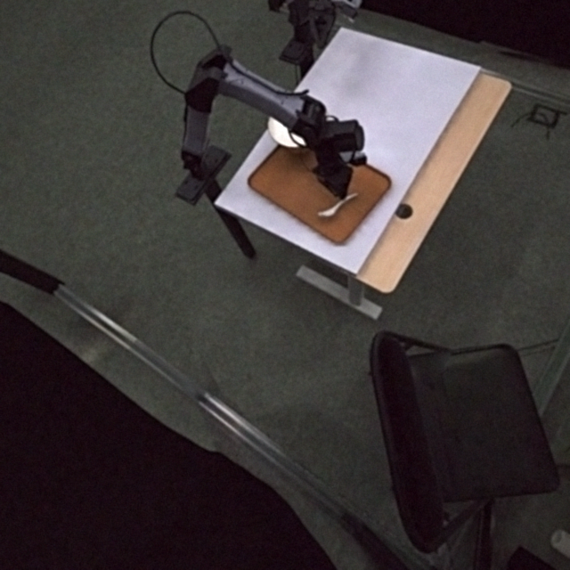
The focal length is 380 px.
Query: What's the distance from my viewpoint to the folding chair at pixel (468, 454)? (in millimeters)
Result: approx. 1032 mm
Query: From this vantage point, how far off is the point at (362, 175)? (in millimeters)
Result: approx. 1134 mm
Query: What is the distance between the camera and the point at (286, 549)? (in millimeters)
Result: approx. 1044 mm
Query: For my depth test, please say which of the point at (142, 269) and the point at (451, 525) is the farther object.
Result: the point at (142, 269)
